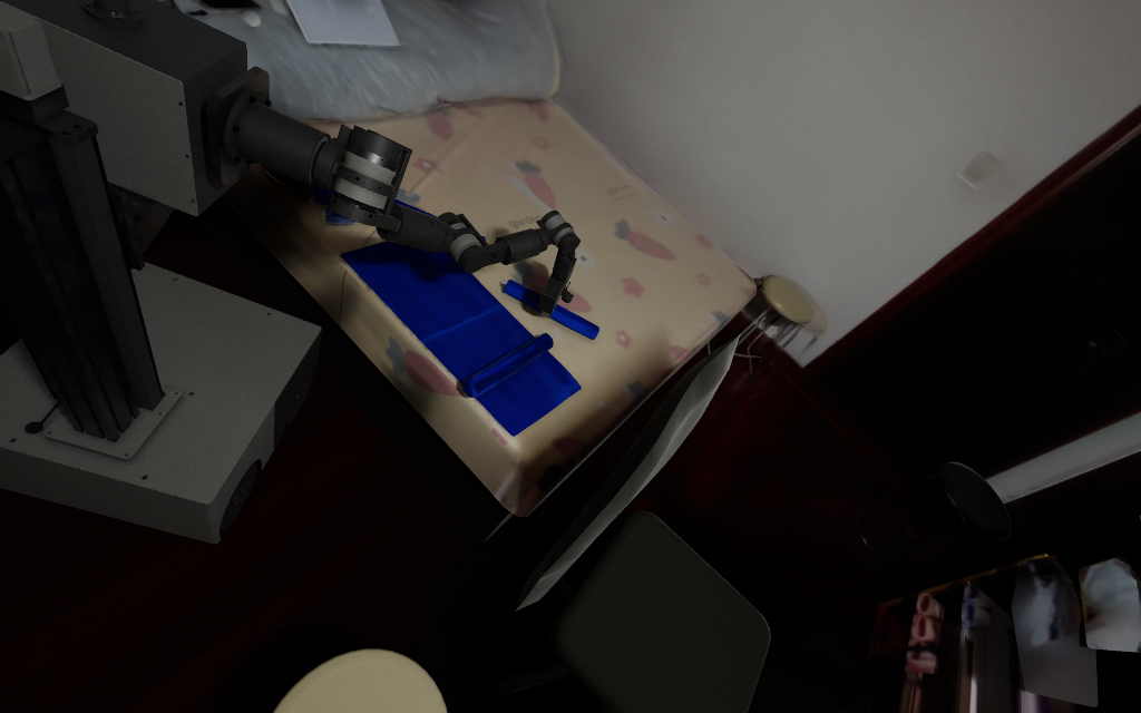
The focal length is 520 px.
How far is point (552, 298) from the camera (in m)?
1.41
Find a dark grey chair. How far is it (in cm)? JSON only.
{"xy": [683, 625], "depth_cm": 126.6}
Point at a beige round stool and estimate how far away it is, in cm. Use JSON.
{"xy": [789, 308], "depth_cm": 243.9}
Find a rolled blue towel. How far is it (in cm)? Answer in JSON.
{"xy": [500, 369], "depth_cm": 135.4}
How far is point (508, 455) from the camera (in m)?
1.32
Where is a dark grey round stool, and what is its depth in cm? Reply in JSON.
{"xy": [974, 510], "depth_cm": 208.8}
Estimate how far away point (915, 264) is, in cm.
232.2
